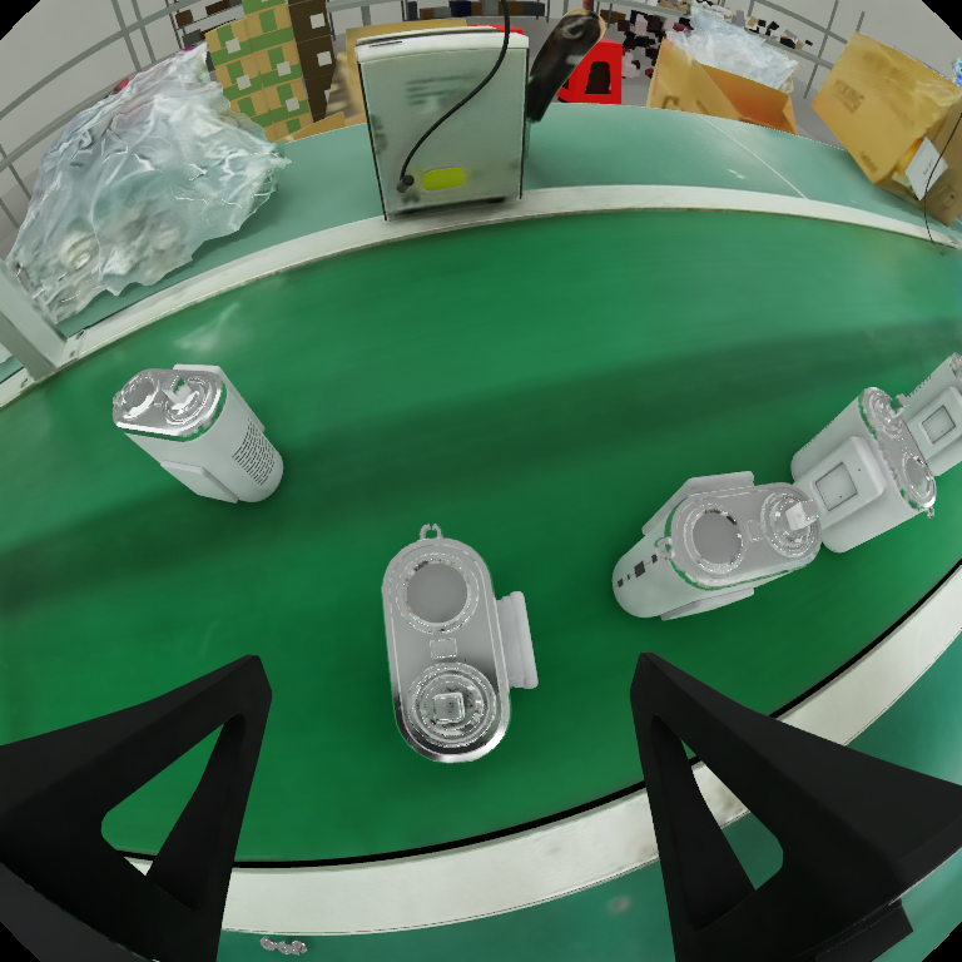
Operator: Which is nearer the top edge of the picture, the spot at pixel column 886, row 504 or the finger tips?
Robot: The spot at pixel column 886, row 504
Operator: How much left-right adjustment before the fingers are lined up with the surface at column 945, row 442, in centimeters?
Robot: 36.6 cm to the right
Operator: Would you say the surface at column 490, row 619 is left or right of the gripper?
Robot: Right
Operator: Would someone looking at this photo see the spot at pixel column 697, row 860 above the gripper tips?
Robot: No
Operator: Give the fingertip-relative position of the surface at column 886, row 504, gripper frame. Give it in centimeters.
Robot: 22.0 cm to the right, 0.8 cm up, 8.0 cm forward
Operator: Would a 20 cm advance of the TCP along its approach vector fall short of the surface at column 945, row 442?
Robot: No
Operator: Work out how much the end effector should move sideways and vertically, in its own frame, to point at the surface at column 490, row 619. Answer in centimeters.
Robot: 1.2 cm to the right, 1.1 cm down
